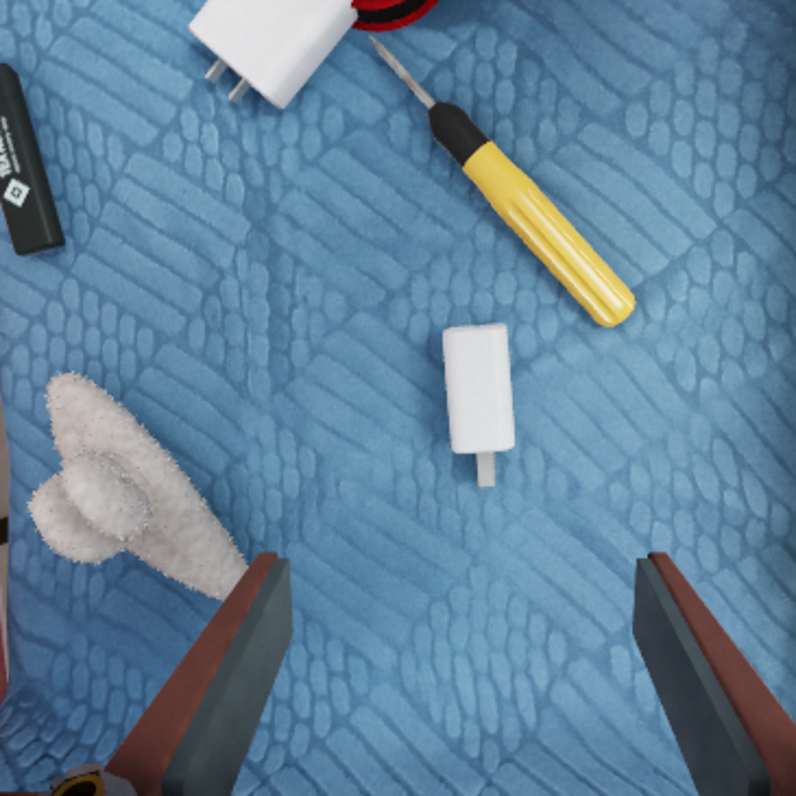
If the gripper moves 40 millimeters in the direction it points, is it still short of the small white charger near (472, 352), or not? yep
For alignment with the small white charger near (472, 352), what lateral step should the arm take? right by 4 millimeters
I need the distance from the fingertips to the yellow handled screwdriver near (511, 184). 149 millimeters
How far ahead of your fingertips is the black rectangular bar near (31, 184), counting only the way the gripper faces? 135 millimeters
